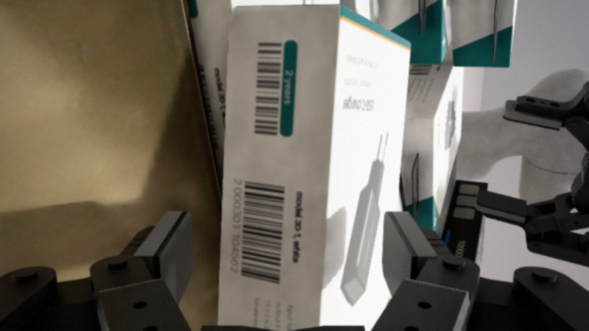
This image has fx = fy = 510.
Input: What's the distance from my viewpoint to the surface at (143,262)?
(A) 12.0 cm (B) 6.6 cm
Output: A
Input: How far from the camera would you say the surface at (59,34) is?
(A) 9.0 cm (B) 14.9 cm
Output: B
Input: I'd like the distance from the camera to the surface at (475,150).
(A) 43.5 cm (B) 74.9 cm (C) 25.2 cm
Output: B
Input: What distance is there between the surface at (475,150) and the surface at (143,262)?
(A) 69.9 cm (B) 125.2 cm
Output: A
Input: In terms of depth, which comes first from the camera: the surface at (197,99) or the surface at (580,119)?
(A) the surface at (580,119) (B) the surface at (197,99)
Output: B
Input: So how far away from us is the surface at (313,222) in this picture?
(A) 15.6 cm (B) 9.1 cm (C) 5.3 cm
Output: A
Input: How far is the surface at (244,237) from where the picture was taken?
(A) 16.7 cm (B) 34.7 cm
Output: A
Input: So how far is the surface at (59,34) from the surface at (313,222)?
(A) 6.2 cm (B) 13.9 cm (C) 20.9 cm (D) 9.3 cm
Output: D
